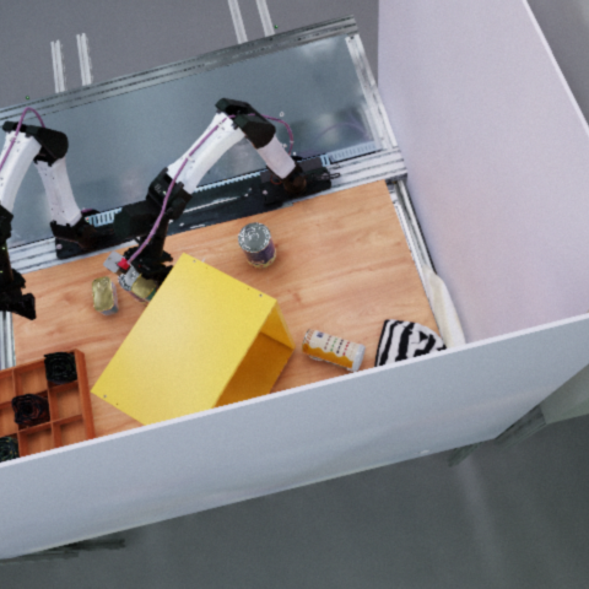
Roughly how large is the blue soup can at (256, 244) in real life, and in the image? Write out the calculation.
Real span ≈ 13.0 cm
Edges: (247, 223), (267, 266)
Span in pixels = sqrt((267 - 247)^2 + (266 - 223)^2) = 47 px
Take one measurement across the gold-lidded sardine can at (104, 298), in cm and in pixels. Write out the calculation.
Real span ≈ 10.5 cm
Edges: (102, 277), (107, 315)
Span in pixels = sqrt((107 - 102)^2 + (315 - 277)^2) = 38 px
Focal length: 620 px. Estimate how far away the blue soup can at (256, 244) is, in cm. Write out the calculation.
Distance from the camera = focal length * real span / span in pixels = 620 * 13.0 / 47 = 171.5 cm
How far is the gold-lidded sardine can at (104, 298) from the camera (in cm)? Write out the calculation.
Distance from the camera = focal length * real span / span in pixels = 620 * 10.5 / 38 = 171.3 cm
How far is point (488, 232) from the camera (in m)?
1.161
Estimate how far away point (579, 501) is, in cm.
210.4
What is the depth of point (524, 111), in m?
0.862
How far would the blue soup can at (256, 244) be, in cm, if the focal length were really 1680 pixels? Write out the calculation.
Distance from the camera = focal length * real span / span in pixels = 1680 * 13.0 / 47 = 464.7 cm
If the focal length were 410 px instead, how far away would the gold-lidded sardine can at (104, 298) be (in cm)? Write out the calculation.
Distance from the camera = focal length * real span / span in pixels = 410 * 10.5 / 38 = 113.3 cm
